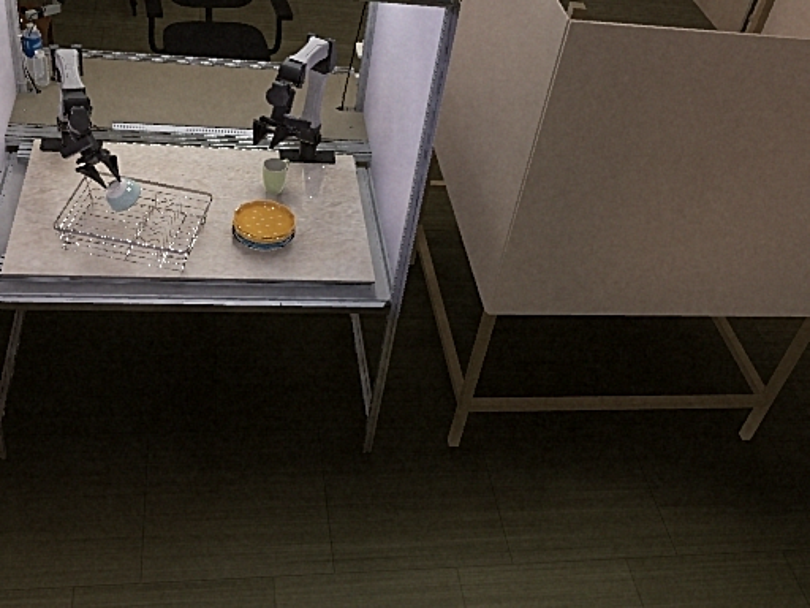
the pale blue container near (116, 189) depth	9 feet
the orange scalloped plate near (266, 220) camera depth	10 feet
